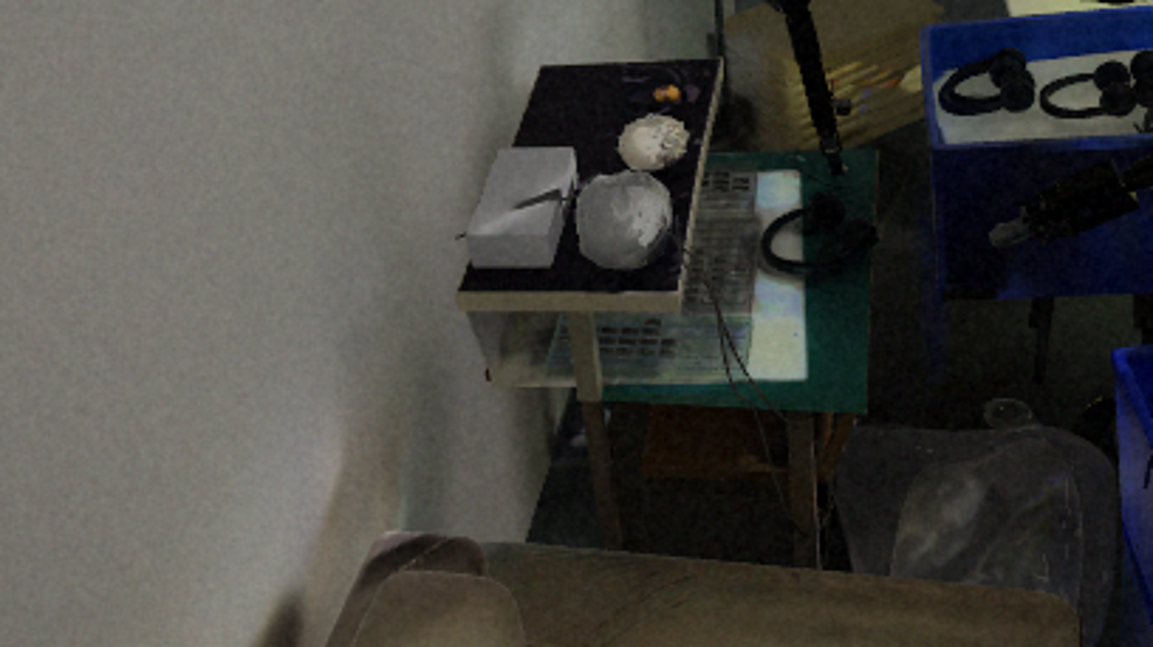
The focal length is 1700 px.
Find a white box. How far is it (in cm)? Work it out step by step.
Position in the image: (529, 213)
Edge pixels: (478, 207), (568, 207)
Size in the image = 568 - 478 = 90 px
Physical size: about 14.4 cm
Distance = focal length * physical size / size in the image = 1700 * 14.4 / 90 = 272.0 cm
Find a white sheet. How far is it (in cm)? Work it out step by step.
Position in the image: (781, 348)
Edge pixels: (751, 316), (805, 316)
Size in the image = 805 - 751 = 54 px
Physical size: about 8.7 cm
Distance = focal length * physical size / size in the image = 1700 * 8.7 / 54 = 273.9 cm
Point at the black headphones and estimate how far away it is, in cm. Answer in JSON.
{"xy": [818, 210], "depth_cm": 294.6}
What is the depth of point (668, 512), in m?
2.852
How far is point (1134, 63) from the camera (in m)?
3.401
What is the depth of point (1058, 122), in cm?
336.3
